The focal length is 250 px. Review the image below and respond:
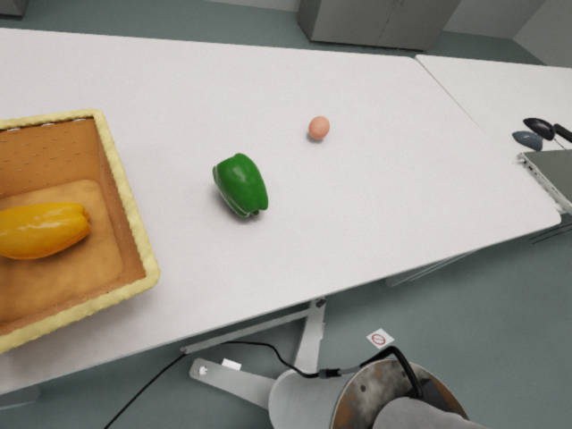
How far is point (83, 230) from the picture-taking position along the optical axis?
1.174 feet

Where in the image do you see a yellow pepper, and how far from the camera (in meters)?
(40,231), 0.321 meters

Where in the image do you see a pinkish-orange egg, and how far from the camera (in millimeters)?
[321, 125], 592 millimeters

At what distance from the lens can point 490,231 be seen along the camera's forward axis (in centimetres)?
59.9

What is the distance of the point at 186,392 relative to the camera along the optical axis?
906mm

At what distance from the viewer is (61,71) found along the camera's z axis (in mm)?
567

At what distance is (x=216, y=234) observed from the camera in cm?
44.4

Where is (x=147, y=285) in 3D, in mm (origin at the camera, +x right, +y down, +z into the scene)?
(-162, 83, 290)

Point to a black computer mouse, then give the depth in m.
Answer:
[535,124], 0.911 m

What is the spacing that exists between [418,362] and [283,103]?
1.244m

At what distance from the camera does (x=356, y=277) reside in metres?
0.459

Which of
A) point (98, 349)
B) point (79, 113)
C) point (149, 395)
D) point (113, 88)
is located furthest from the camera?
point (149, 395)

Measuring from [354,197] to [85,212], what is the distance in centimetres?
49.9

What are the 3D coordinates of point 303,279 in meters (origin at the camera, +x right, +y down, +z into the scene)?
(0.031, 0.114, 0.435)

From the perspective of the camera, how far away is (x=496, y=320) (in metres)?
1.337

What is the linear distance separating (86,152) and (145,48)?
1.411 ft

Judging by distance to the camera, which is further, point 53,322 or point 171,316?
point 171,316

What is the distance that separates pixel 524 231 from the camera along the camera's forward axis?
623 mm

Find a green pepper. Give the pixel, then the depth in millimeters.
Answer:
(233, 172), 409 millimeters

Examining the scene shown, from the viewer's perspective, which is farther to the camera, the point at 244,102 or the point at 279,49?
the point at 279,49

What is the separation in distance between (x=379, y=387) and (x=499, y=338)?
1.372 meters
